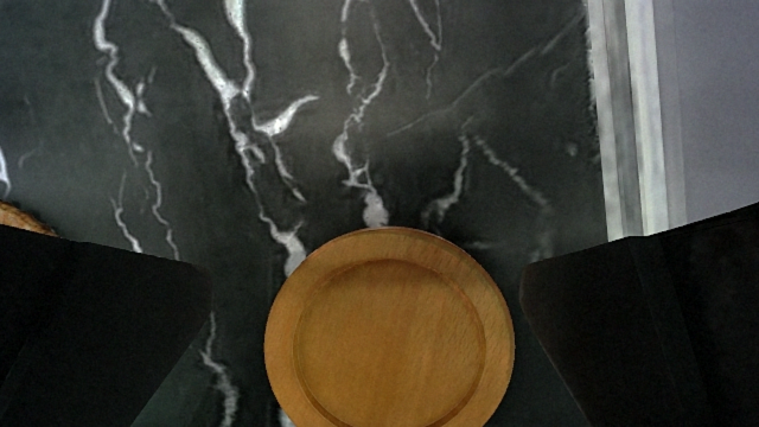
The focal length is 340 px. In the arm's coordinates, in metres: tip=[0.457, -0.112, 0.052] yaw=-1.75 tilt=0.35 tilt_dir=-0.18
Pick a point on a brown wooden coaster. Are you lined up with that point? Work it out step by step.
Brown wooden coaster: at (355, 307)
Where the gripper would land: (367, 236)
Error right in the picture ~ -0.004 m
Error up in the picture ~ -0.026 m
Picture right, in the arm's axes = (cos(yaw), sin(yaw)) = (cos(-1.75), sin(-1.75)) = (-0.178, -0.984)
Picture up, in the arm's axes = (-sin(yaw), cos(yaw)) = (0.984, -0.178)
Move = error right * picture right + error up * picture up = -0.004 * (-0.178, -0.984) + (-0.026) * (0.984, -0.178) = (-0.025, 0.009) m
Goal = tip + move = (0.457, -0.112) + (-0.025, 0.009) = (0.432, -0.103) m
Length of the move = sqrt((-0.025)**2 + 0.009**2) = 0.027 m
Lined up (within 0.02 m)? 0.027 >= 0.02, so no
